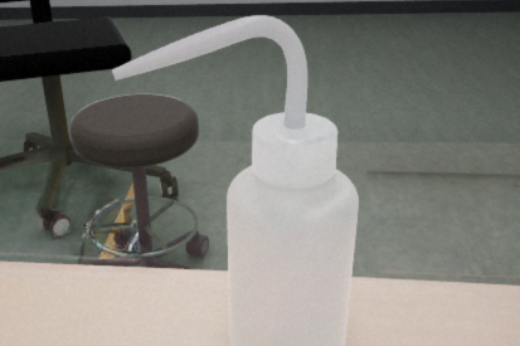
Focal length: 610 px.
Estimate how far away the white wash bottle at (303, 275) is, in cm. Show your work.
True span: about 4.9 cm
Edge pixels: (228, 274), (351, 277)
Apparent span = sqrt((351 - 228)^2 + (277 - 274)^2) = 123 px
Depth = focal length * true span / apparent span = 610 * 4.9 / 123 = 24.3 cm
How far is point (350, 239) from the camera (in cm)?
23.0
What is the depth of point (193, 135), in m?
1.274
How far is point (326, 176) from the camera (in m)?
0.221
